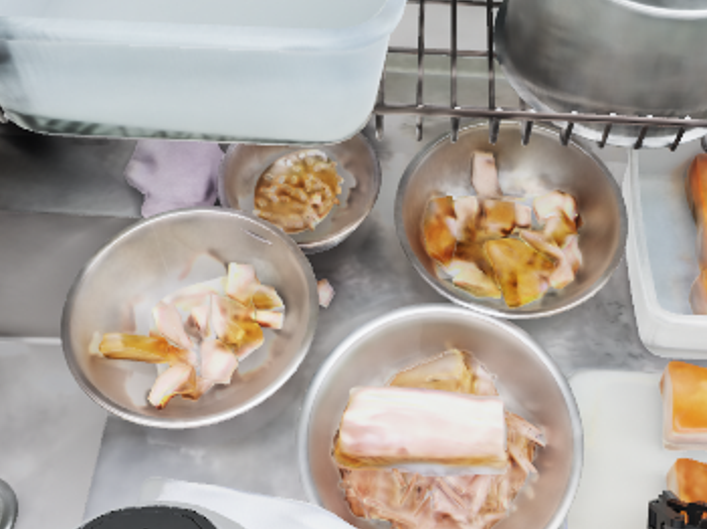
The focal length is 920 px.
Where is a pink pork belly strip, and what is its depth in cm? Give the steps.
Pixel: (427, 427)
Edge pixels: (339, 425), (506, 438)
Size in pixels = sqrt((506 - 339)**2 + (438 - 425)**2) = 168 px
Actual size ~ 15.5 cm
Depth = focal length * actual size / size in pixels = 920 * 15.5 / 168 = 84.9 cm
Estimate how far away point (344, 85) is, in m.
0.518
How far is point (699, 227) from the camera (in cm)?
107.6
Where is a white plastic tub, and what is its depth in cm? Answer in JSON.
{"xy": [665, 249], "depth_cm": 107.8}
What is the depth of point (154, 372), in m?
0.943
